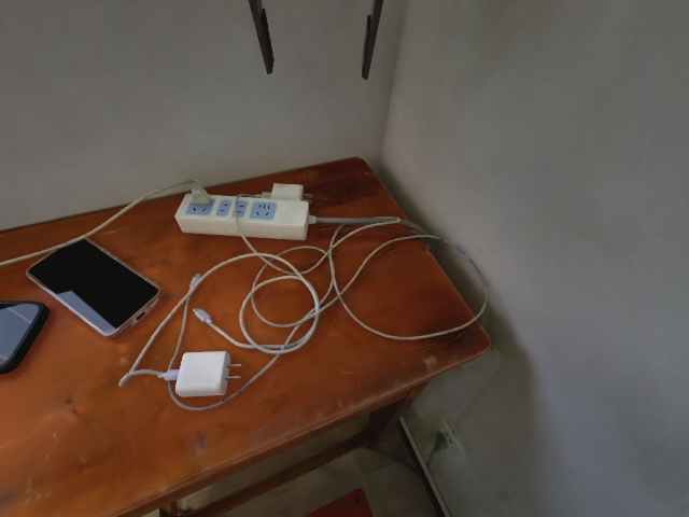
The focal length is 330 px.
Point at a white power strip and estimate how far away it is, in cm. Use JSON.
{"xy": [295, 224], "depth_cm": 45.7}
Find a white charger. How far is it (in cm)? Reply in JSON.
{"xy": [284, 191], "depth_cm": 50.6}
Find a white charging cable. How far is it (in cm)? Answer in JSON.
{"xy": [126, 376], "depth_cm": 32.4}
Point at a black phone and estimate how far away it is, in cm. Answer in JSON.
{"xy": [107, 309], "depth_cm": 38.5}
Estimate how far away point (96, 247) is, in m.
0.440
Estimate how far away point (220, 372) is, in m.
0.336
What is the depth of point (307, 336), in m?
0.383
